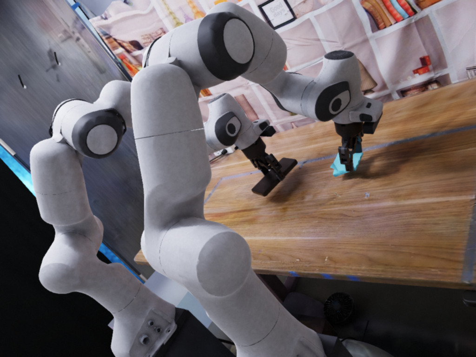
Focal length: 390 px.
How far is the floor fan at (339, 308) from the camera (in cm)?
183.2
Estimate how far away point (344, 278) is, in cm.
90.2
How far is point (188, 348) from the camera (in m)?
1.119
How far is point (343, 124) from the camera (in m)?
1.032
